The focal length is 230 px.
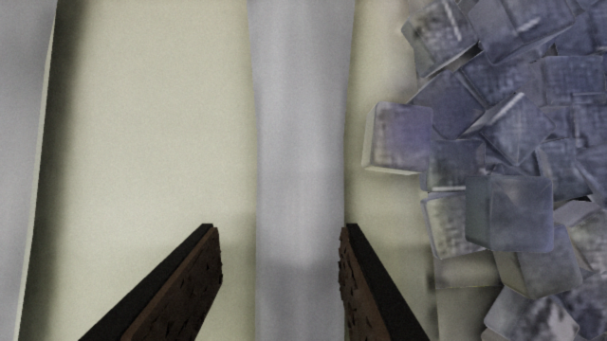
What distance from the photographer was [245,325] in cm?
11.1

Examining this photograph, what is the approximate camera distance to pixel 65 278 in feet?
0.370

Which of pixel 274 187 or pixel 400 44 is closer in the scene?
pixel 274 187

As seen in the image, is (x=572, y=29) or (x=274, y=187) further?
(x=572, y=29)

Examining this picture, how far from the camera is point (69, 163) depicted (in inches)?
4.62

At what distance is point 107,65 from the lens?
12.2cm

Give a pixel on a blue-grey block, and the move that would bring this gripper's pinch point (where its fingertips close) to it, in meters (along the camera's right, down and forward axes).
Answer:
[490, 217], offset (0.087, -0.013, 0.006)

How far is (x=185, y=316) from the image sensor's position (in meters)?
0.062

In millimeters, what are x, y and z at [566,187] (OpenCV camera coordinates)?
(125, 8, 109)

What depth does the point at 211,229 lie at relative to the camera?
0.273ft

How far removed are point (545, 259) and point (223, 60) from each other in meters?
0.187

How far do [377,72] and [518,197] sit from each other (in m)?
0.084

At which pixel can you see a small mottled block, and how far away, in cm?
(447, 226), 10.9 cm

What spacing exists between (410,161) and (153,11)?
0.154 m

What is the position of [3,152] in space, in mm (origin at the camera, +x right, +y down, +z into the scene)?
(-127, -7, 97)

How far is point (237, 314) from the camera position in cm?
11.1

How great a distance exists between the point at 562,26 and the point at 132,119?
0.654 feet

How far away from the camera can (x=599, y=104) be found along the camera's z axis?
4.32 inches
